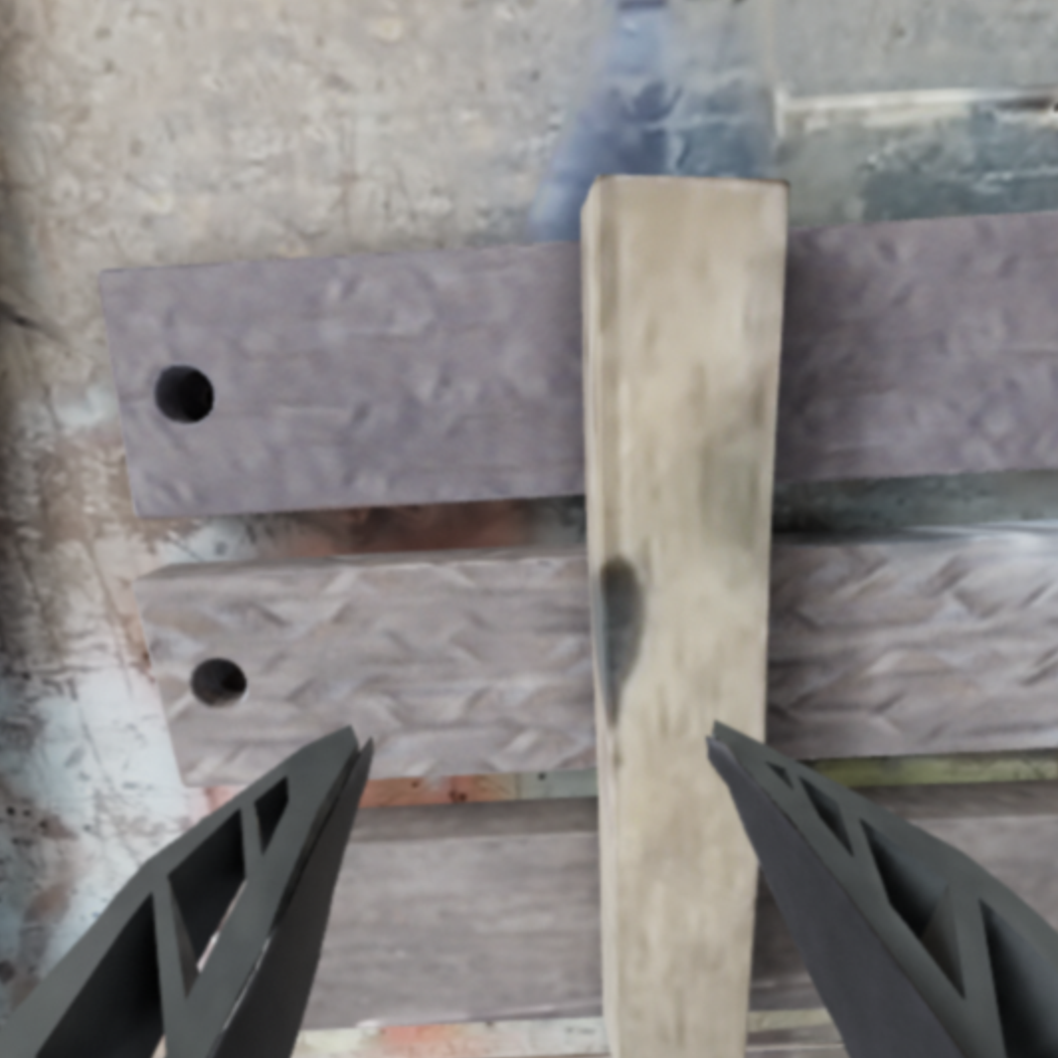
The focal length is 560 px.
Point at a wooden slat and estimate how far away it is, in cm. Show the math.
Pixel: (677, 635)
Edges: (590, 629), (767, 636)
Apparent span = √((767 - 590)² + (636 - 629)²) = 177 px
True span ≈ 4.6 cm
Distance from the camera = focal length × true span / apparent span = 560 × 4.6 / 177 = 14.6 cm
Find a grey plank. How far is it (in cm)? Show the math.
Pixel: (277, 639)
Edges: (155, 676), (592, 655)
Apparent span = √((592 - 155)² + (676 - 655)²) = 438 px
True span ≈ 13.4 cm
Distance from the camera = focal length × true span / apparent span = 560 × 13.4 / 438 = 17.1 cm
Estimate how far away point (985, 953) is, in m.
0.06
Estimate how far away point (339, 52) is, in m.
0.16
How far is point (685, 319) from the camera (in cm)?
13.5
